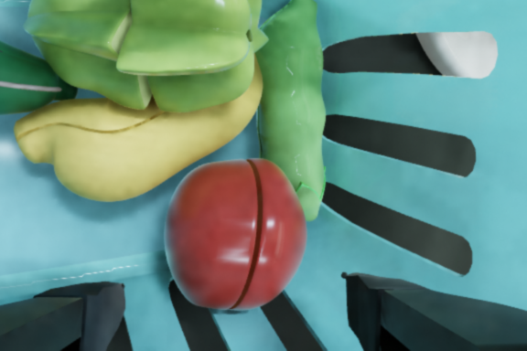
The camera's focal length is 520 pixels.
In the wrist camera's image, what's the vertical gap between the red fruit at pixel (226, 226) and the gripper's pointing direction (m)?
=> Offset is 0.011 metres up.
Quick check: fingertips to the surface at (188, 122), along the approach axis, how far (m)?
=> 0.032 metres.
gripper has to go left to reach the surface at (188, 122)? Return a boolean.
=> True
From the wrist camera view, how far is the surface at (256, 265) from the fingertips (m)?
=> 0.014 metres in a straight line.
right shift needed to reach the surface at (182, 123)? Return a boolean.
=> False
